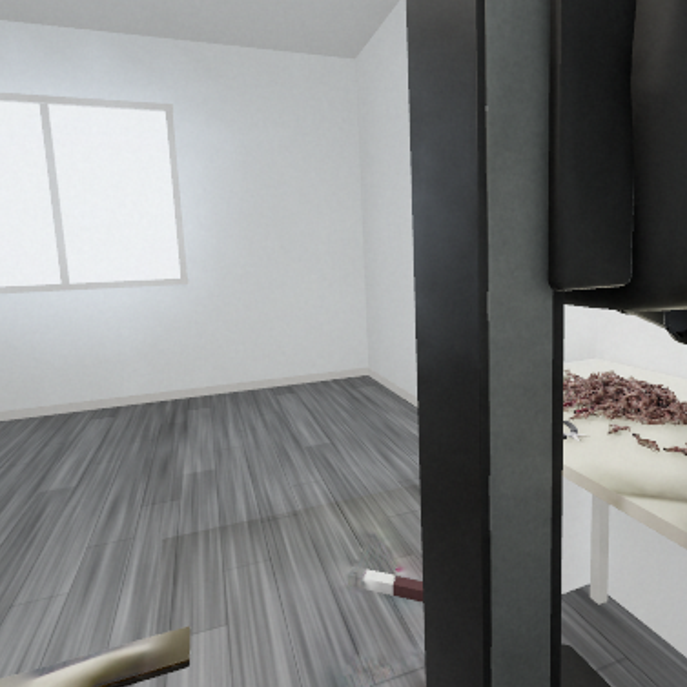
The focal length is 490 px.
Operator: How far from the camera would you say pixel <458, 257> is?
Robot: 44.5 centimeters.
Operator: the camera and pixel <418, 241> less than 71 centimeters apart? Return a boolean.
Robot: True
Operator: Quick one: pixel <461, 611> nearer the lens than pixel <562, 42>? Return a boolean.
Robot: False
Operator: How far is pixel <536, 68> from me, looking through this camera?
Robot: That's 39.4 centimeters.
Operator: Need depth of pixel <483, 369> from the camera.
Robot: Looks like 42.8 centimeters.
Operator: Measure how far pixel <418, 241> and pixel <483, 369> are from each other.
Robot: About 17.2 centimeters.
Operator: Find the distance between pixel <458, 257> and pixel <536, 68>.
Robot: I get 17.3 centimeters.
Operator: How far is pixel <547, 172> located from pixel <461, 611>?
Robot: Roughly 44.3 centimeters.
